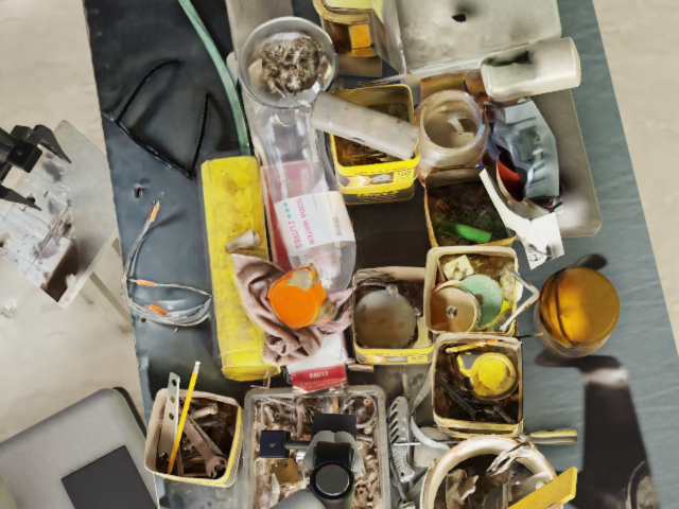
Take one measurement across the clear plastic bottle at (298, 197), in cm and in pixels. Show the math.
Real span ≈ 10.7 cm
Edge pixels: (273, 205), (338, 186)
Span in the image = √((338 - 273)² + (205 - 186)²) = 68 px
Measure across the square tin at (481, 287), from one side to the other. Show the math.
Real span ≈ 14.0 cm
Edge pixels: (481, 246), (481, 334)
Span in the image = 334 - 246 = 88 px
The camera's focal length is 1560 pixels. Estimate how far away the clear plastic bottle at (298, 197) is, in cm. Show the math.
Distance = focal length × real span / span in the image = 1560 × 10.7 / 68 = 245.5 cm
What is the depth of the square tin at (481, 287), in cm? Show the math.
Distance = focal length × real span / span in the image = 1560 × 14.0 / 88 = 248.2 cm
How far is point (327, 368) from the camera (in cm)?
248.2
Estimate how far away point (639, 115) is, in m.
3.573
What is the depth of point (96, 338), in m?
3.496
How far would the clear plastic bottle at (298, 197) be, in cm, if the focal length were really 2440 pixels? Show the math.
Distance = focal length × real span / span in the image = 2440 × 10.7 / 68 = 383.9 cm
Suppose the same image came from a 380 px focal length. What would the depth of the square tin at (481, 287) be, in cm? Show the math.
Distance = focal length × real span / span in the image = 380 × 14.0 / 88 = 60.5 cm
